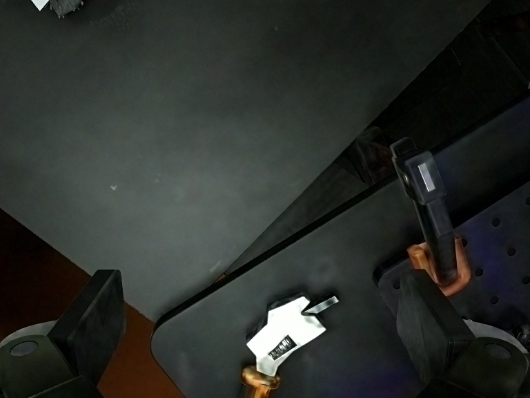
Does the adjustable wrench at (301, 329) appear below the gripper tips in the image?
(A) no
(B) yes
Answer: B
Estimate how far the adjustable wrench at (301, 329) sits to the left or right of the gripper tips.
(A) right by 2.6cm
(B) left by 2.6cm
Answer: A
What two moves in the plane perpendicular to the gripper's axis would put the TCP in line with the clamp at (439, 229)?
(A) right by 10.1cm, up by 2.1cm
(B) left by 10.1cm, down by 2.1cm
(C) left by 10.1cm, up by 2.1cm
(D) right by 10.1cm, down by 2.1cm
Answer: D
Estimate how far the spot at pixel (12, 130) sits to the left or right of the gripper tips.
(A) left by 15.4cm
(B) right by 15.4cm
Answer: A
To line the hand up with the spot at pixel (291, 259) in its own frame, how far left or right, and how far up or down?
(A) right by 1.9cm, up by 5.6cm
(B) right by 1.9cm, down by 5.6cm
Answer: B
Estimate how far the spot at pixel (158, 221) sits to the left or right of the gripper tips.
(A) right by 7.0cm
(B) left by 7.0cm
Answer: B
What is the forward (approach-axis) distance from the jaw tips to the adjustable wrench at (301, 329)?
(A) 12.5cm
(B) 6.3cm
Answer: A
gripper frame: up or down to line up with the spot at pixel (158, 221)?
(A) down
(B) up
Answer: A
